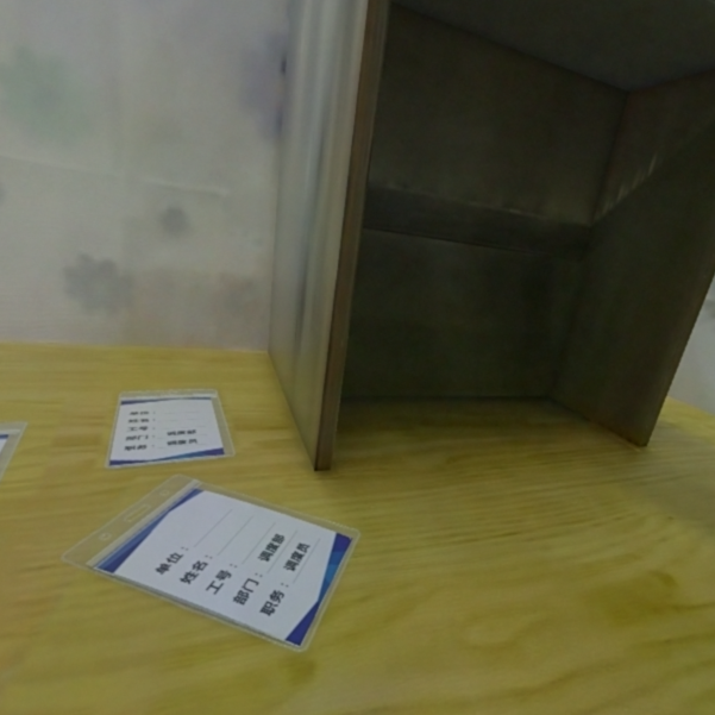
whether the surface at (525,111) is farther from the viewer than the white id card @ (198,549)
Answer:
yes
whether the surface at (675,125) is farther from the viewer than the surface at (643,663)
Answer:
yes
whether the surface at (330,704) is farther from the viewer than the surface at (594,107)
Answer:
no
